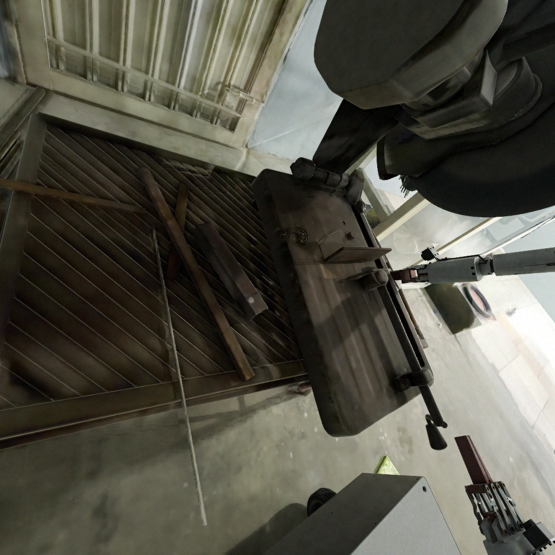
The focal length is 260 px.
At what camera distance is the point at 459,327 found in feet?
5.931

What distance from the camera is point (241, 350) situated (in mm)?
353

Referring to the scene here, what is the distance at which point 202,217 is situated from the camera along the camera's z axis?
1.502ft

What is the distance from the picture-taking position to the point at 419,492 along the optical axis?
1.900 feet

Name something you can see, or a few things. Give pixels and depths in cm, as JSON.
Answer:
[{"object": "dark oval ring", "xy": [487, 315], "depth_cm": 176.4}, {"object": "long reddish brown bar", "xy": [243, 298], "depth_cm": 38.6}]

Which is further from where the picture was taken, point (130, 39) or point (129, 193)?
point (130, 39)

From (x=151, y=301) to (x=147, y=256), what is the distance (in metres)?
0.072

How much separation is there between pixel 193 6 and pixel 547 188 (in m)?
1.380

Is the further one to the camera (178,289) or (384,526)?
(384,526)

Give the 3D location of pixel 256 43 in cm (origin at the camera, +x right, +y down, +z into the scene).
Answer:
(-9.9, -110.8, 121.5)

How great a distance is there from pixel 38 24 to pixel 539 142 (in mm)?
1551

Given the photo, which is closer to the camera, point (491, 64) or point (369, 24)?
point (369, 24)

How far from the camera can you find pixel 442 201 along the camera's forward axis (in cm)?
45.2

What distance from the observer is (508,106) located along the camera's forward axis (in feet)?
1.110

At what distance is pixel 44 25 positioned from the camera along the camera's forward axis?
953mm

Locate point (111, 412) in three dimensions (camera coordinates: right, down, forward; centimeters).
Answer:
(-16.9, 13.7, 26.1)

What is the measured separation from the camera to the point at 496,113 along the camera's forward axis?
0.343 m

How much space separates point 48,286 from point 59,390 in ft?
0.381
